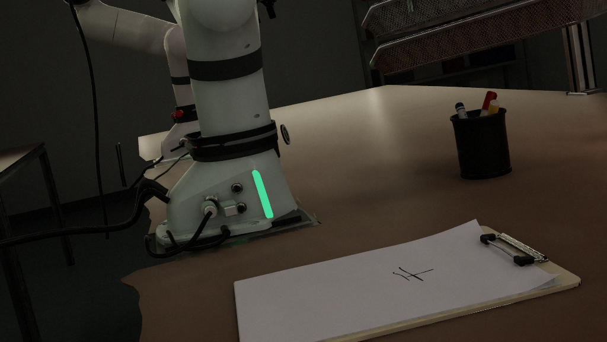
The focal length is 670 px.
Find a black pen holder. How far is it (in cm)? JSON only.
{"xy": [487, 149], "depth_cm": 105.9}
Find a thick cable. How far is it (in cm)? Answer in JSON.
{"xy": [70, 232], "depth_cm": 108.4}
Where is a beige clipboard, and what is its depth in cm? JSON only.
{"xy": [573, 279], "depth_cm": 62.0}
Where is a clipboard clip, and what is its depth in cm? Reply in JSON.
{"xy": [531, 259], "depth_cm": 66.7}
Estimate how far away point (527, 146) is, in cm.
125.6
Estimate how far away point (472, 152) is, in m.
1.068
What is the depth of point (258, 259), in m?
0.879
